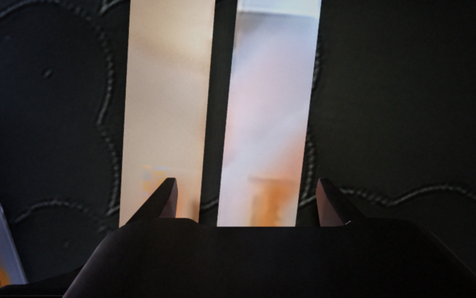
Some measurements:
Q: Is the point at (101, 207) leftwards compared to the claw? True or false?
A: true
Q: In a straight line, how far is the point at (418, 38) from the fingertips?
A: ~12.4 cm
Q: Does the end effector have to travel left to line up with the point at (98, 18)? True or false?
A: true
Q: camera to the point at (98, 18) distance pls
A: ~18.3 cm
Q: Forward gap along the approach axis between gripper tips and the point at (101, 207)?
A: ~2.3 cm
